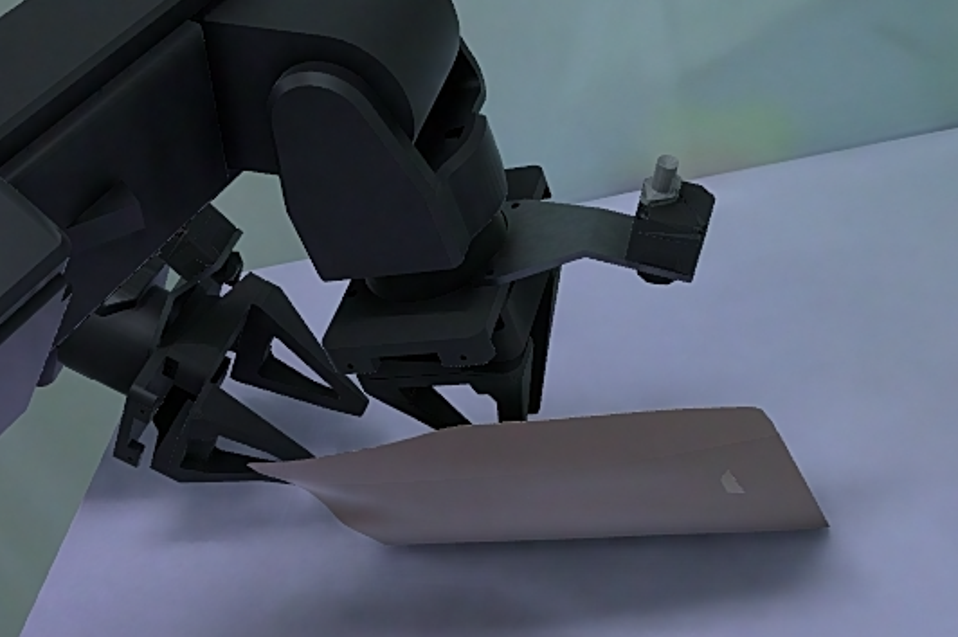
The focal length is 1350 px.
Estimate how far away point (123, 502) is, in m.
0.77
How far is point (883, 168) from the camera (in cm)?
75.4
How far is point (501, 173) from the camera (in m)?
0.48
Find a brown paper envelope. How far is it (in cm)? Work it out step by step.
Position in the image: (571, 470)
Endpoints: (299, 485), (797, 467)
Span in pixels = √((797 − 299)² + (485 − 467)²) = 498 px
Real span ≈ 20.6 cm
Depth = focal length × real span ÷ span in pixels = 1350 × 20.6 ÷ 498 = 55.8 cm
